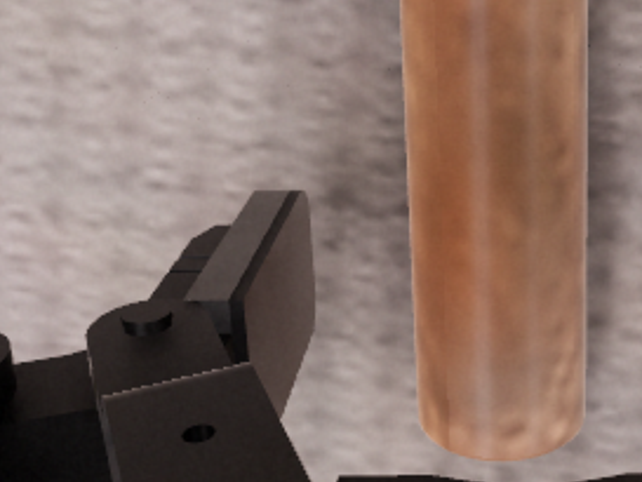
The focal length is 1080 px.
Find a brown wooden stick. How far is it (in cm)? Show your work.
Position in the image: (483, 208)
Edges: (402, 69), (587, 69)
Span in the image = 587 - 402 = 185 px
Real span ≈ 2.5 cm
Depth = focal length * real span / span in the image = 1080 * 2.5 / 185 = 14.6 cm
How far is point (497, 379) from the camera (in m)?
0.152
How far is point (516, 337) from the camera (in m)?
0.151
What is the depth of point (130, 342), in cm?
10.5
